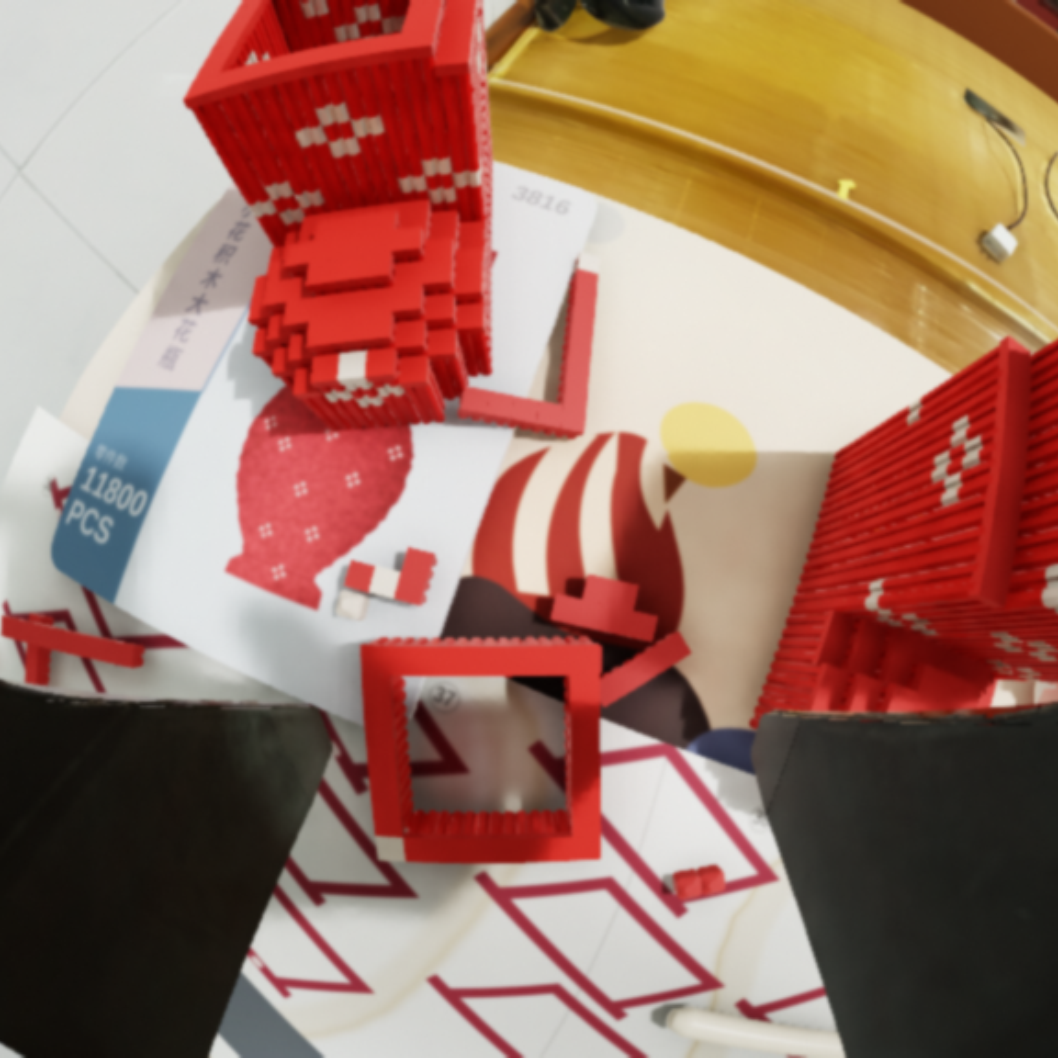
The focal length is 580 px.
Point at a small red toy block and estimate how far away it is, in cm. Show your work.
Location: (594, 612)
Opposite edges: (601, 631), (613, 578)
Span in the image = √((613 - 601)² + (631 - 578)²) = 54 px
True span ≈ 1.4 cm
Depth = focal length × true span / span in the image = 580 × 1.4 / 54 = 15.0 cm
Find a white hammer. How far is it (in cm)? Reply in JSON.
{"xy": [779, 1038], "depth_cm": 12.4}
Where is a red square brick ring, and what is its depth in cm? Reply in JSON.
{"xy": [471, 836], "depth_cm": 12.5}
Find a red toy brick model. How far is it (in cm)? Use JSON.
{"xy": [403, 283], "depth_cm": 12.2}
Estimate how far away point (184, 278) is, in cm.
16.1
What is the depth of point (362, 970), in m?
0.13
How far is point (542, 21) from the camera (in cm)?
57.6
